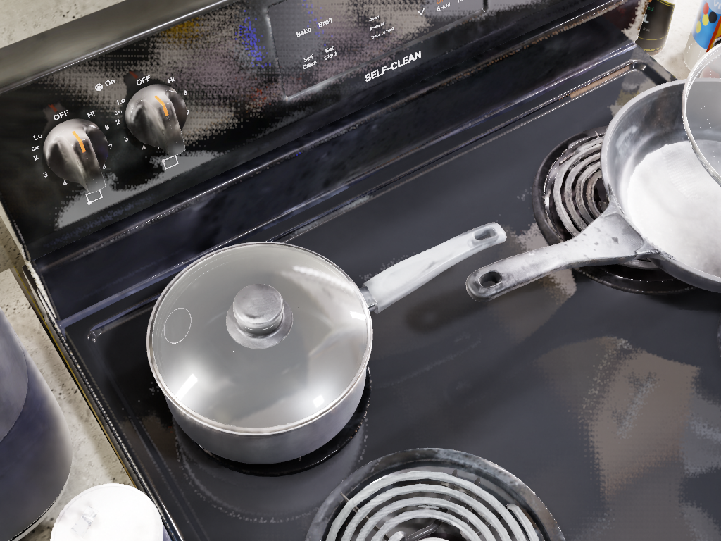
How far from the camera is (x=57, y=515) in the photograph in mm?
915

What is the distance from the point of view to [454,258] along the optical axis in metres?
0.90

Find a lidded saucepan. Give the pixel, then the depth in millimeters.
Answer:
[228, 346], 828 millimeters

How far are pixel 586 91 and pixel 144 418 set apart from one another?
636 mm

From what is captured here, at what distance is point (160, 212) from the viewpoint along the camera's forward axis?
3.062 ft

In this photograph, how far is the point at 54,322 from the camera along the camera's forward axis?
97.2 centimetres

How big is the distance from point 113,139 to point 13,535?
14.14 inches

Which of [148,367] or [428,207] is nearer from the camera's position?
[148,367]

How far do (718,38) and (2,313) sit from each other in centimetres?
85.3

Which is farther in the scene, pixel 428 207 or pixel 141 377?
pixel 428 207

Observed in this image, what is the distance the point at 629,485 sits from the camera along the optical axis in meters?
0.89

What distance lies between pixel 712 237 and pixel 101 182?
614 mm

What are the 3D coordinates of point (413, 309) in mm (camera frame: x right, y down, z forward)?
(53, 39, 989)

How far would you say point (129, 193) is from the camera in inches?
34.12

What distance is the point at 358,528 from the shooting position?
0.88m

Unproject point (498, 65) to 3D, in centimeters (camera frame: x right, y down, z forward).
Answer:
(15.0, -22.2, 107.3)

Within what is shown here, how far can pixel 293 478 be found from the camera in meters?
0.89

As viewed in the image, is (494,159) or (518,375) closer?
(518,375)
